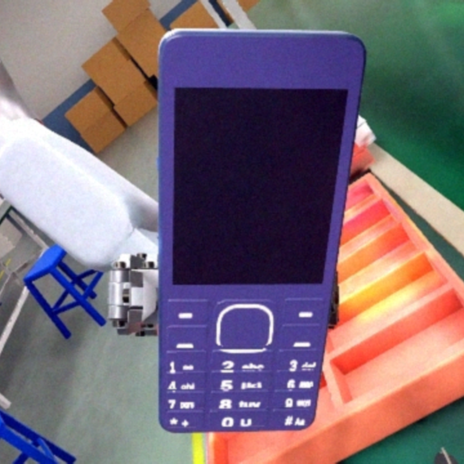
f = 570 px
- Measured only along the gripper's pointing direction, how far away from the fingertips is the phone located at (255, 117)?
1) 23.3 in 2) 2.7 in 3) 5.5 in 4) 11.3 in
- 2
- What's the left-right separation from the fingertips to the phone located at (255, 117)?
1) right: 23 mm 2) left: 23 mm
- 1
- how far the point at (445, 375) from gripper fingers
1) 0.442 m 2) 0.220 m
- 1
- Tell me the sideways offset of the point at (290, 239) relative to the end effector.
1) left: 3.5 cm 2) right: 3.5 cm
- 2
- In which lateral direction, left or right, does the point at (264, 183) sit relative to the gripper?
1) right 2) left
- 1
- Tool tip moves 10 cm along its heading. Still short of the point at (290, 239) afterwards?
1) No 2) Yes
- 1
